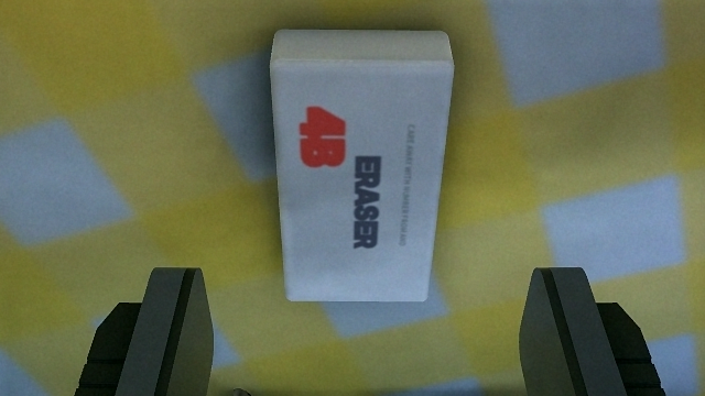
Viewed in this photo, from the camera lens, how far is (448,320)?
186 mm

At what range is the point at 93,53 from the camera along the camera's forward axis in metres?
0.137

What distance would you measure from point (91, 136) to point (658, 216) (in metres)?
0.119

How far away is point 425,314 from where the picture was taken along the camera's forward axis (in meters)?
0.184

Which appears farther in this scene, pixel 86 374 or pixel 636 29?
pixel 636 29

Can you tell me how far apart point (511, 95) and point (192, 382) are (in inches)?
3.06

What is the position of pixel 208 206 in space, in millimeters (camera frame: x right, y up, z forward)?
(-31, -2, 161)

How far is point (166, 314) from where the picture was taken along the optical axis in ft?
0.353

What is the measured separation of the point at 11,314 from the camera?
184mm

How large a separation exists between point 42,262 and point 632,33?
134 millimetres

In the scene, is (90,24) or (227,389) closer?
(90,24)

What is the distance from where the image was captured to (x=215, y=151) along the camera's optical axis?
0.152 meters

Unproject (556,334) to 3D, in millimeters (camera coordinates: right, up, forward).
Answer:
(29, -19, 106)

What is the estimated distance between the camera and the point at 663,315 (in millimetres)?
184

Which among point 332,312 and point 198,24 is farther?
point 332,312

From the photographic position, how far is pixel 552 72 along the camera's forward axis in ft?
0.458

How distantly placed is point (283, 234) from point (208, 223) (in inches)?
0.93
